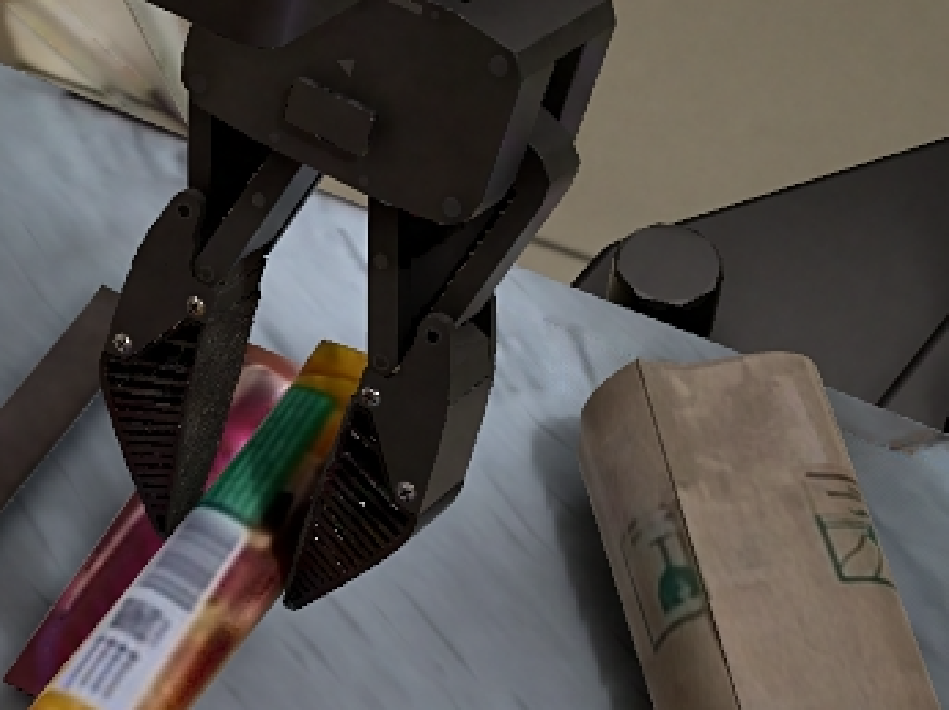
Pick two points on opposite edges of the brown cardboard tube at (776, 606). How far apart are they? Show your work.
Physical span ≈ 7.2 cm
Opposite edges: (636, 650), (891, 572)
Span in the image = √((891 - 636)² + (650 - 572)²) = 267 px
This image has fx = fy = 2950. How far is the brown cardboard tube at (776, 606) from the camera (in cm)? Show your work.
Distance from the camera = focal length × physical span / span in the image = 2950 × 7.2 / 267 = 79.6 cm
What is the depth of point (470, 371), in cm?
69.3
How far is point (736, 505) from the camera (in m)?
0.804
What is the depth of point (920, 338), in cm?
145.1
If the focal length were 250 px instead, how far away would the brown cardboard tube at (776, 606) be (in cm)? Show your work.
Distance from the camera = focal length × physical span / span in the image = 250 × 7.2 / 267 = 6.7 cm
